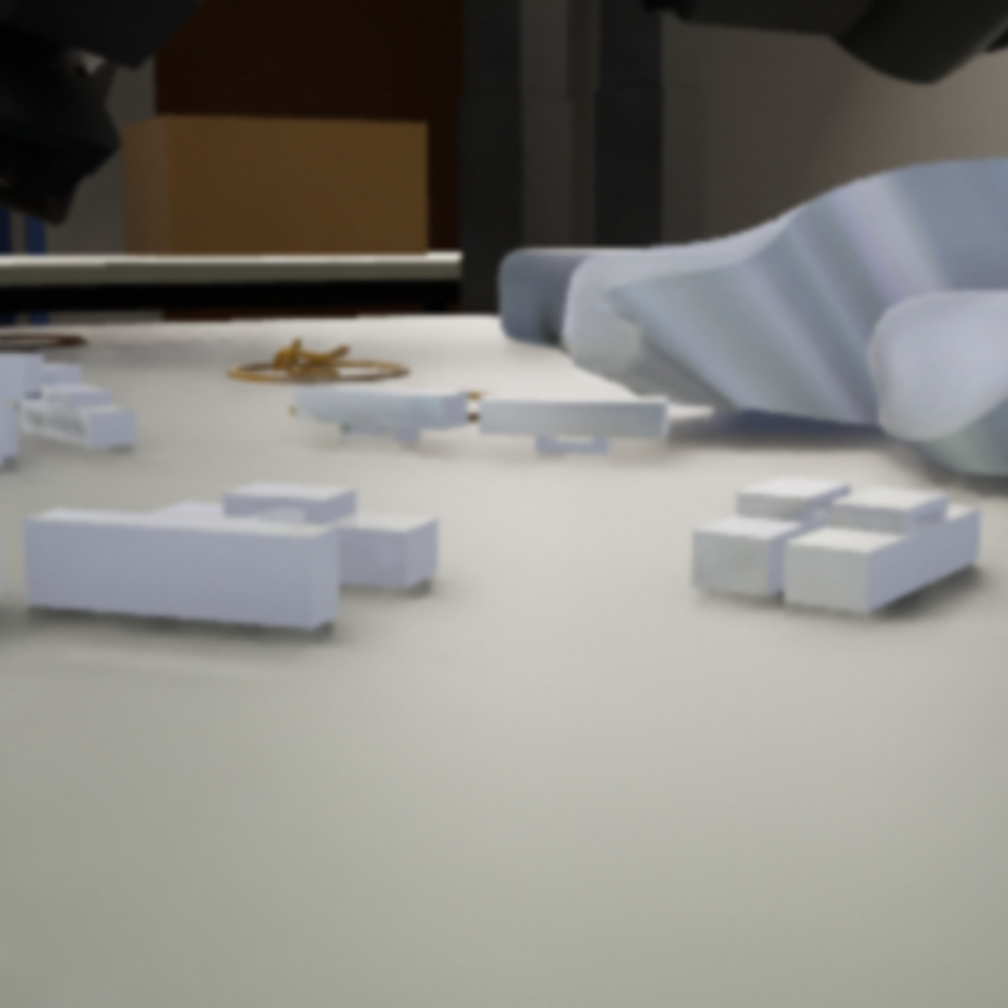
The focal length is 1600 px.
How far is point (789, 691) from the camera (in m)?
0.118
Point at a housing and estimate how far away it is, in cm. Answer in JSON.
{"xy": [523, 411], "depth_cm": 24.1}
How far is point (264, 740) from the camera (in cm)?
10.6
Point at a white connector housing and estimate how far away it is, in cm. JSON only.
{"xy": [379, 404], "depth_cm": 25.3}
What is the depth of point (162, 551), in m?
0.137
